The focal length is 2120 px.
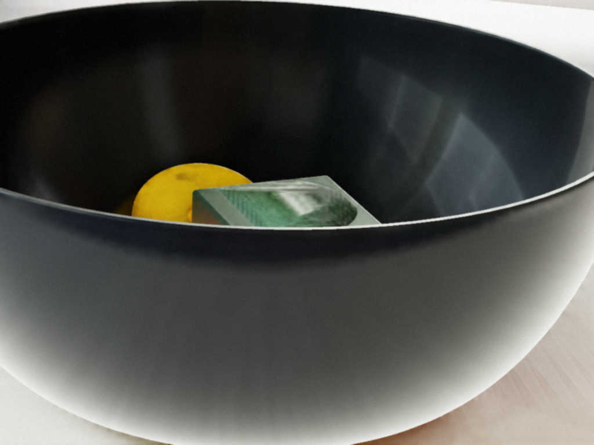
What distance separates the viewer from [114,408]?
0.45m

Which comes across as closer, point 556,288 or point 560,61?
point 556,288

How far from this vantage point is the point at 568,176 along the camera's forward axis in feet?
1.70

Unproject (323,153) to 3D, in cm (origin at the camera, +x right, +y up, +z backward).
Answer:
(0.7, 1.9, -56.9)

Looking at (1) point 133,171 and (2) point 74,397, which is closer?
(2) point 74,397

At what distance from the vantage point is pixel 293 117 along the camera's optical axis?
57.1cm

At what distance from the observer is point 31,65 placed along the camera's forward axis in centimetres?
54.6

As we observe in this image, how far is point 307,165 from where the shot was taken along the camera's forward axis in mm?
569

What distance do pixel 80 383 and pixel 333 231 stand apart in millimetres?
70

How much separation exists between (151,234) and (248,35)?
0.17 meters

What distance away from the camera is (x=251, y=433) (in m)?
0.45

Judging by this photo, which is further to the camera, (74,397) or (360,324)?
(74,397)

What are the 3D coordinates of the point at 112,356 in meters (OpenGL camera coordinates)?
(-0.037, -0.027, -0.431)

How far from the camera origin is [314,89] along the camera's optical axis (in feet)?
1.87

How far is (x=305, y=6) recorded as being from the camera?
1.859 ft

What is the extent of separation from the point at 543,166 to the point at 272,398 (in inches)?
5.00

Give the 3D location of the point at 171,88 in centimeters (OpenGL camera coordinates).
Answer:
(-3.4, 3.6, -56.8)

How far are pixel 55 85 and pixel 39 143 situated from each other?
0.02 m

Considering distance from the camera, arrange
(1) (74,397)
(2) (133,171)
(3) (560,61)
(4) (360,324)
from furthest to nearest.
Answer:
1. (2) (133,171)
2. (3) (560,61)
3. (1) (74,397)
4. (4) (360,324)

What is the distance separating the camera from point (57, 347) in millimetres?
438

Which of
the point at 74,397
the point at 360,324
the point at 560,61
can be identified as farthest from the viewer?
the point at 560,61

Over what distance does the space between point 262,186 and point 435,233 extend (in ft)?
0.38
